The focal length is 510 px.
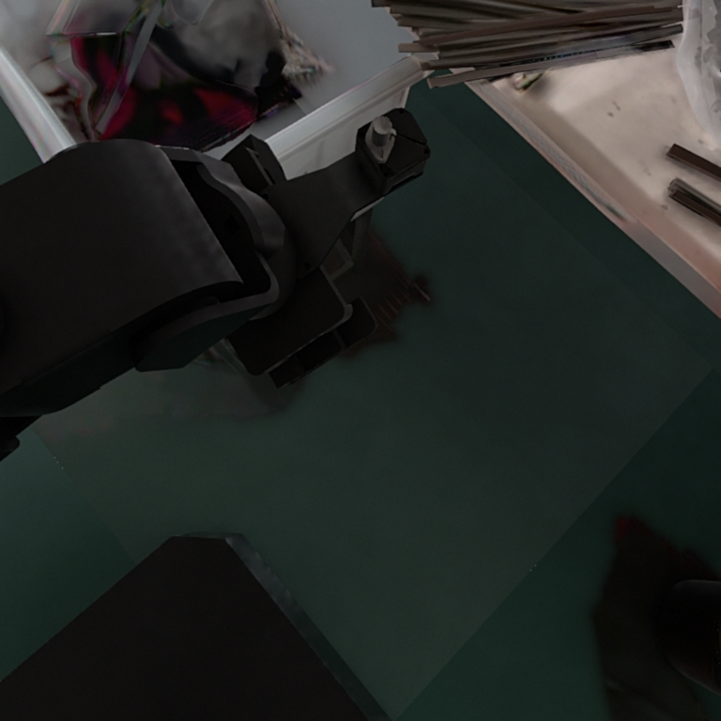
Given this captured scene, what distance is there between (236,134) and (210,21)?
0.578 ft

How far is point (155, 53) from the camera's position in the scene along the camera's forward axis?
90.5 centimetres

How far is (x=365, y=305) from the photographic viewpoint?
0.280 metres

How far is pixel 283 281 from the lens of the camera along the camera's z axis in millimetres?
245

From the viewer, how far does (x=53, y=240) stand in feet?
0.522

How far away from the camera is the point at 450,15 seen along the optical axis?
552 mm

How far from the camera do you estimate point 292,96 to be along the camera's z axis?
96.9cm

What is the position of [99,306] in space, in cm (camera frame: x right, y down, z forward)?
(-8.1, -1.7, 15.9)

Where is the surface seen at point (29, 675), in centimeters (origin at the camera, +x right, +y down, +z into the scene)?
(-50.3, 47.9, 78.3)

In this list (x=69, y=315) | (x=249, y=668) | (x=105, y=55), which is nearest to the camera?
(x=69, y=315)

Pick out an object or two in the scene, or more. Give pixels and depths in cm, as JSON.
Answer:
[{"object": "long dark brown strip", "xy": [704, 169], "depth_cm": 52.4}, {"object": "dark brown strap", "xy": [480, 33], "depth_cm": 54.7}]

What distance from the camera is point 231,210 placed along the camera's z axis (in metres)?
0.209

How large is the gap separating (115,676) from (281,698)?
0.257m

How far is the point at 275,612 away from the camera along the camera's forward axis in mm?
833

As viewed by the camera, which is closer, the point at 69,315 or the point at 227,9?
the point at 69,315

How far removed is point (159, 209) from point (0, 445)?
11.1 cm

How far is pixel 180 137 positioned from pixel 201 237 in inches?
33.44

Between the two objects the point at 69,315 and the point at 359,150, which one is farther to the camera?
the point at 359,150
